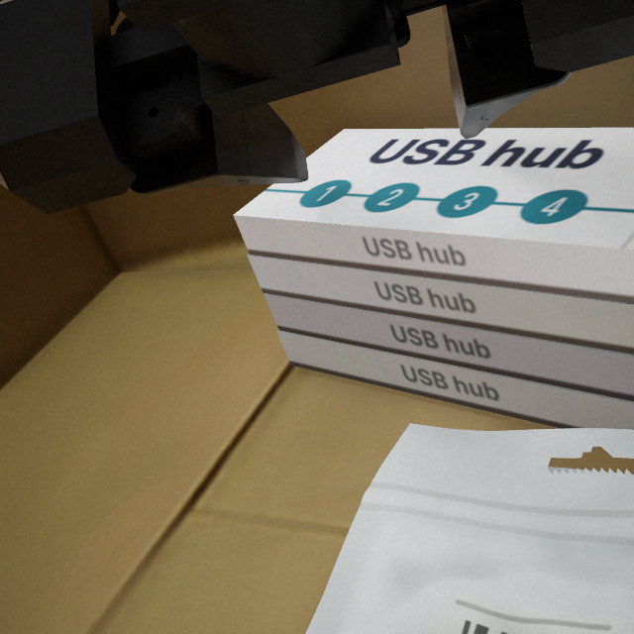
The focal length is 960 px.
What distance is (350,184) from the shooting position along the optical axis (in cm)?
34.1

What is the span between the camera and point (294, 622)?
277 mm

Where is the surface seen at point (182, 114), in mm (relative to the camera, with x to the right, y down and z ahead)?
(-37, -55, 261)

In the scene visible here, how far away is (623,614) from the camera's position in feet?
0.64

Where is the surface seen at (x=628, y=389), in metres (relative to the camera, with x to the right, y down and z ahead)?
(0.090, 0.021, 0.275)

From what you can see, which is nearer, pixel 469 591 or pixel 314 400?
pixel 469 591

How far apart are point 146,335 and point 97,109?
0.22 m

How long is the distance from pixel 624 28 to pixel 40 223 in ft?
1.11

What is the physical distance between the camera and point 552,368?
0.29 metres

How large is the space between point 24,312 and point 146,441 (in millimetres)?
132

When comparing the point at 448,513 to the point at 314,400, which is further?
the point at 314,400

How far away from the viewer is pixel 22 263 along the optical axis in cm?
47.5

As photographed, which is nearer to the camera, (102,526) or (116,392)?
(102,526)

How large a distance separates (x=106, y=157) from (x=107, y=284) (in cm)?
27.7

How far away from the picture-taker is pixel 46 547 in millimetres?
346

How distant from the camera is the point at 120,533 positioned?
1.109 ft

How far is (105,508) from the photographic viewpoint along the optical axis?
13.90 inches
